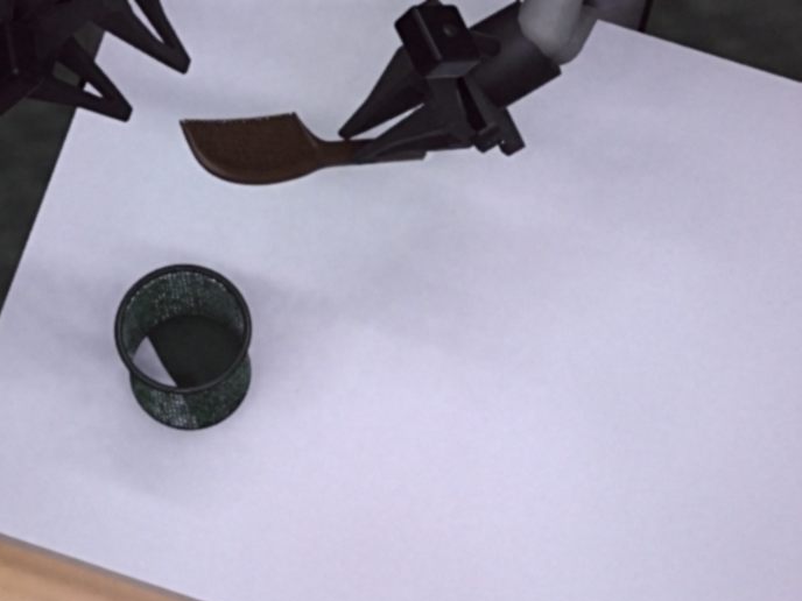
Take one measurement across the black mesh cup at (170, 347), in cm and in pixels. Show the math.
Physical span ≈ 8.7 cm
Endpoints: (116, 347), (249, 347)
Apparent span = 249 − 116 = 133 px
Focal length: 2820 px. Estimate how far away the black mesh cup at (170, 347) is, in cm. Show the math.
Depth = focal length × physical span / apparent span = 2820 × 8.7 / 133 = 184.5 cm
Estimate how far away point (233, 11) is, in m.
2.026
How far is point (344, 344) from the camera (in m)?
1.950
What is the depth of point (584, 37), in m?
1.820
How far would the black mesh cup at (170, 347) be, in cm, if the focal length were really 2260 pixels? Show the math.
Depth = focal length × physical span / apparent span = 2260 × 8.7 / 133 = 147.8 cm
